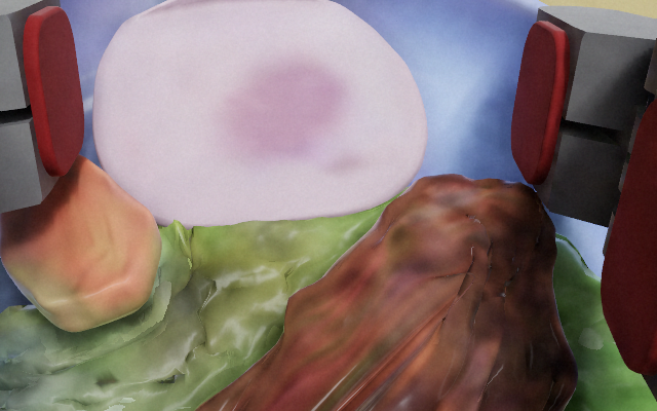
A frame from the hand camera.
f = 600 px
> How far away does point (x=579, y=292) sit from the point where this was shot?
137 millimeters
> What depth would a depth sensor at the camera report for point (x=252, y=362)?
126 millimeters
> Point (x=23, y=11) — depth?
106 millimeters
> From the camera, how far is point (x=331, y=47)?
161 millimeters
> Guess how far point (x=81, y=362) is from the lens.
122 millimeters
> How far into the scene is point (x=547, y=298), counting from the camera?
111 millimeters
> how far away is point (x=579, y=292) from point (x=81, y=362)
109 millimeters
